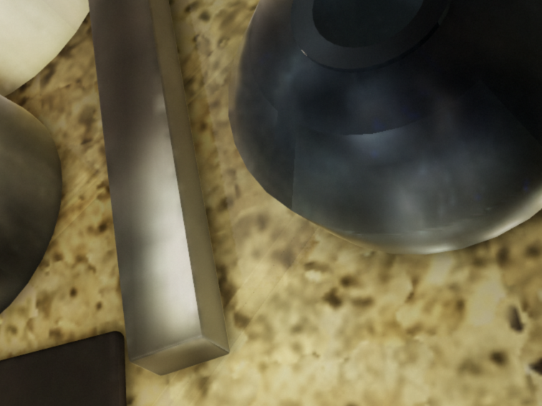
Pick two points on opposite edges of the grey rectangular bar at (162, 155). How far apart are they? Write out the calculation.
True size: about 3.6 cm
Edge pixels: (106, 166), (194, 150)
Apparent size = sqrt((194 - 106)^2 + (166 - 150)^2) = 89 px
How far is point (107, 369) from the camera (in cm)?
32.5
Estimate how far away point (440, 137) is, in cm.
24.4
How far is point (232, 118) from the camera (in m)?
0.305
